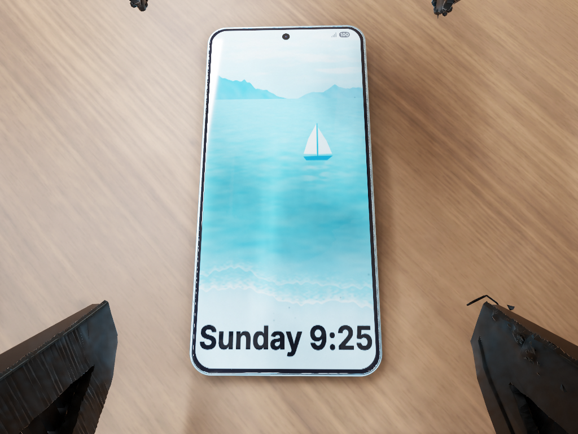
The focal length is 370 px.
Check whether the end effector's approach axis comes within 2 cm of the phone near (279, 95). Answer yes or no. no
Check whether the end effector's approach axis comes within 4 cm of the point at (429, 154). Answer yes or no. no
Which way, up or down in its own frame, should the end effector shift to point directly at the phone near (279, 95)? up
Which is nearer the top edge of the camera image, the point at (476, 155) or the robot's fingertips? the point at (476, 155)
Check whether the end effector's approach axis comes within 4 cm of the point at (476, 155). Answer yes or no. no
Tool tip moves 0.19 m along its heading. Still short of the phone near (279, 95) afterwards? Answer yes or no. no
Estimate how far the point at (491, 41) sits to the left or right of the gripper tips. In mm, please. right 95 mm
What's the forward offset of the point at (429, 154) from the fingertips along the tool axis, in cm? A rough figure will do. ~8 cm
